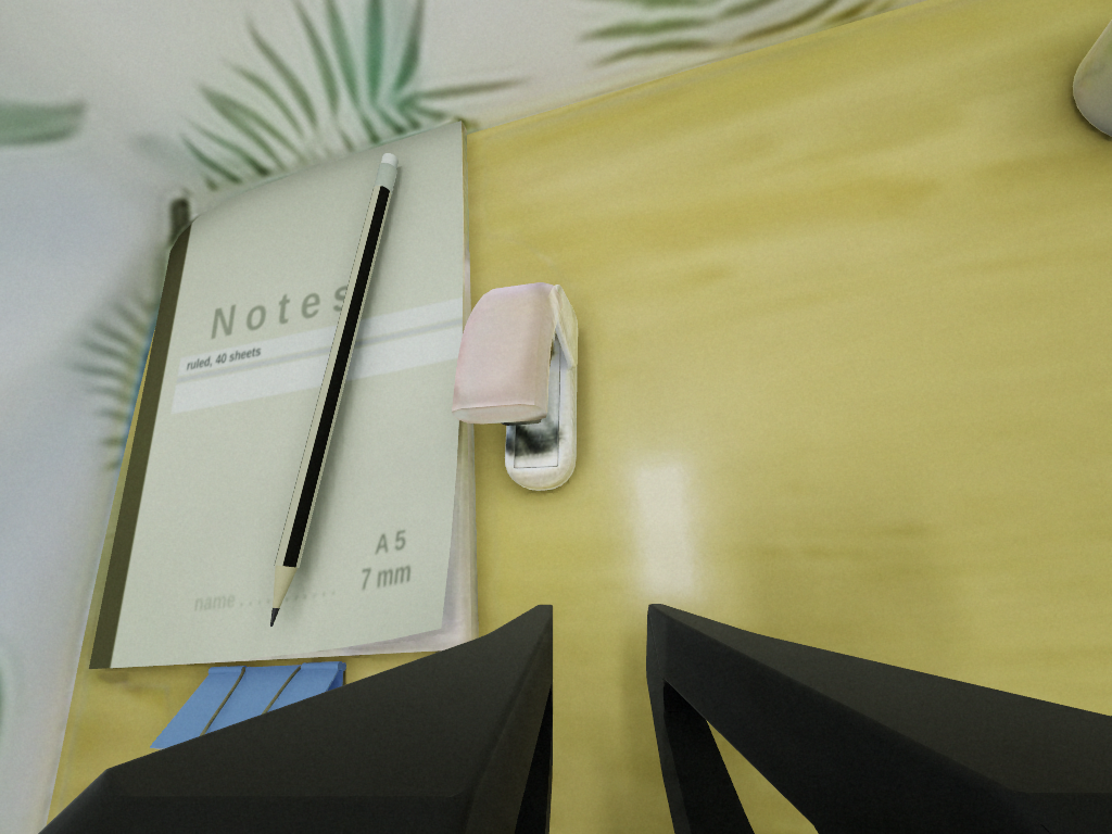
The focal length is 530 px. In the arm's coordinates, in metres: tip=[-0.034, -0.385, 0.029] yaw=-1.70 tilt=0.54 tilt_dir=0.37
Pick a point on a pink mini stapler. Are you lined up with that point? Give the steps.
Pink mini stapler: pixel (520, 357)
Spot straight below the gripper: (642, 622)
Offset right in the image ≈ -0.022 m
Offset up in the image ≈ 0.067 m
Image right, in the arm's axes = (cos(yaw), sin(yaw)) = (cos(-1.70), sin(-1.70)) = (-0.129, -0.992)
Image up, in the arm's axes = (-sin(yaw), cos(yaw)) = (0.992, -0.129)
Move = offset right × image right + offset up × image up = -0.022 × (-0.129, -0.992) + 0.067 × (0.992, -0.129) = (0.069, 0.013) m
Goal = tip + move = (-0.034, -0.385) + (0.069, 0.013) = (0.035, -0.372) m
Distance to move = √(0.069² + 0.013²) = 0.070 m
Lined up (within 0.02 m)? 0.070 ≥ 0.02, so no
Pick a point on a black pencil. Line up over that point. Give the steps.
Black pencil: pixel (319, 422)
Spot straight below the gripper: (642, 622)
Offset right in the image ≈ -0.107 m
Offset up in the image ≈ 0.066 m
Image right, in the arm's axes = (cos(yaw), sin(yaw)) = (cos(-1.70), sin(-1.70)) = (-0.129, -0.992)
Image up, in the arm's axes = (-sin(yaw), cos(yaw)) = (0.992, -0.129)
Move = offset right × image right + offset up × image up = -0.107 × (-0.129, -0.992) + 0.066 × (0.992, -0.129) = (0.079, 0.098) m
Goal = tip + move = (-0.034, -0.385) + (0.079, 0.098) = (0.045, -0.287) m
Distance to move = √(0.079² + 0.098²) = 0.126 m
Lined up before moving (within 0.02 m)? 0.126 ≥ 0.02, so no
